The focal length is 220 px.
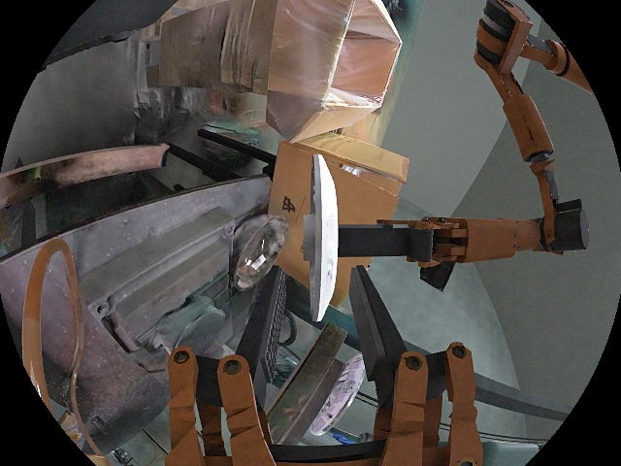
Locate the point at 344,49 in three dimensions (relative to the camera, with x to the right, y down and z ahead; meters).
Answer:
(0.122, -0.649, 0.575)

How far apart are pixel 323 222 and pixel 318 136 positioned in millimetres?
565

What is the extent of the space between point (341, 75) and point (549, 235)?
780 millimetres

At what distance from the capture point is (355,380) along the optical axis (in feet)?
0.706

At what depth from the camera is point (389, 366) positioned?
6.1cm

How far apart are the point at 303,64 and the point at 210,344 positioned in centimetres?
53.2

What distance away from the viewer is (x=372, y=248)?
0.524 feet

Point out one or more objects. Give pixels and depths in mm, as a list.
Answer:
- curved metal slab [310,376]: 217 mm
- lined cardboard box [318,44]: 256 mm
- orange-brown hose [65,247]: 94 mm

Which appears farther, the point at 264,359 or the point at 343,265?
the point at 343,265

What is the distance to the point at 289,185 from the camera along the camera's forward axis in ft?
1.803

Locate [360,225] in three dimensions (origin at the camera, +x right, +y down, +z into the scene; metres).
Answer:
(0.049, -0.007, 0.211)

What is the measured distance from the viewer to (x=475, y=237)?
0.493 feet

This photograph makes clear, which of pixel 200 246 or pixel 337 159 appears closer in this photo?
pixel 200 246

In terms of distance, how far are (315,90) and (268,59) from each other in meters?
0.133

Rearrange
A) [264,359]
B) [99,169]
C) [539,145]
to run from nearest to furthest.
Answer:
1. [264,359]
2. [539,145]
3. [99,169]

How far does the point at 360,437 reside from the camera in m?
0.241

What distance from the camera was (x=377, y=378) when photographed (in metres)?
0.070

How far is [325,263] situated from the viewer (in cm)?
11.9
